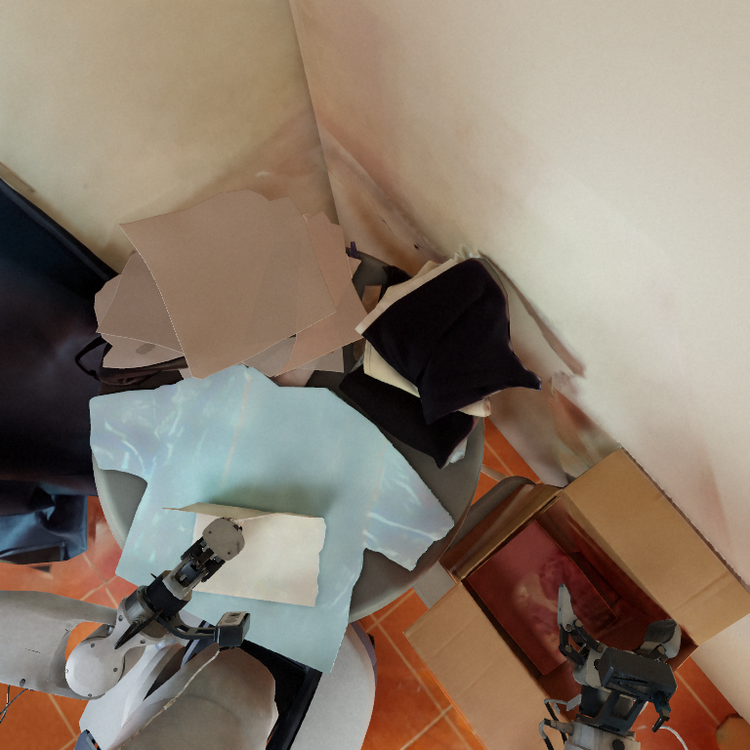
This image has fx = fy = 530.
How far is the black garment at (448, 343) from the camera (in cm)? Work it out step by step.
True size ≈ 20.0 cm
Edges: (424, 283), (473, 403)
Size in the image = √((473 − 424)² + (403 − 283)²) = 130 px
Distance from the camera = focal length × true size ÷ size in the image = 530 × 20.0 ÷ 130 = 81.5 cm
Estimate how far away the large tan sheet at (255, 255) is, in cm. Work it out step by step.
True size ≈ 29.0 cm
Edges: (163, 300), (308, 231)
Size in the image = √((308 − 163)² + (300 − 231)²) = 161 px
Distance from the camera = focal length × true size ÷ size in the image = 530 × 29.0 ÷ 161 = 95.5 cm
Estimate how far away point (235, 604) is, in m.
0.89
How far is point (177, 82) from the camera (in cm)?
80.2
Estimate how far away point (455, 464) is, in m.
0.92
